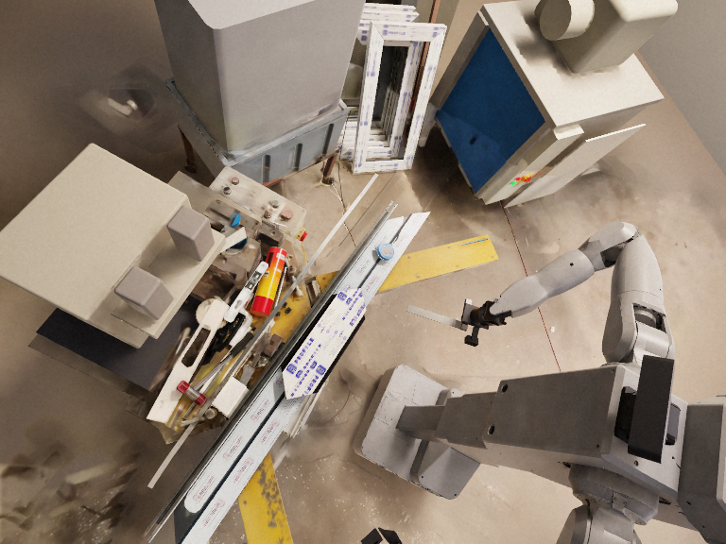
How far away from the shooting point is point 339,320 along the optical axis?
1347 millimetres

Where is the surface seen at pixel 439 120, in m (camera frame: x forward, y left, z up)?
(2.742, -0.525, 1.046)

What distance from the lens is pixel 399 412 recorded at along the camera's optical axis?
204.7 cm

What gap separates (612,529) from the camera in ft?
2.416

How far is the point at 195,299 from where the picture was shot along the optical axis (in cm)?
133.0

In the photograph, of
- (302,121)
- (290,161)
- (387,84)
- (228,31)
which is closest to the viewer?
(228,31)

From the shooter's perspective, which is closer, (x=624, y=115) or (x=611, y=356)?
(x=611, y=356)

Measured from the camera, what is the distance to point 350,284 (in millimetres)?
1445

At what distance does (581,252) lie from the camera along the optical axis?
47.87 inches

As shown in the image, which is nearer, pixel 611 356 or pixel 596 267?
pixel 611 356

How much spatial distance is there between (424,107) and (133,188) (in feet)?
6.498

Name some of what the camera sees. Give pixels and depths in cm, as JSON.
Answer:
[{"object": "grey try square", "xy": [417, 311], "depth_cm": 146.4}, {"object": "beige blue machine", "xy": [532, 64], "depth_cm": 202.0}, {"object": "long dark profile", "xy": [251, 395], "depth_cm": 124.9}, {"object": "long film covered profile", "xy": [245, 461], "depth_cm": 118.6}]

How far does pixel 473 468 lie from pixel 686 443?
1.250 meters

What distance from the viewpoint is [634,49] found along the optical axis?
2052 millimetres

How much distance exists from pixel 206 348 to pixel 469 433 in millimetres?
876

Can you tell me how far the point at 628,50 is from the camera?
203.1 centimetres

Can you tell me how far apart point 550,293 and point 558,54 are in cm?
156.2

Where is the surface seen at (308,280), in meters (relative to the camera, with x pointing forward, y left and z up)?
(1.449, 0.198, -0.033)
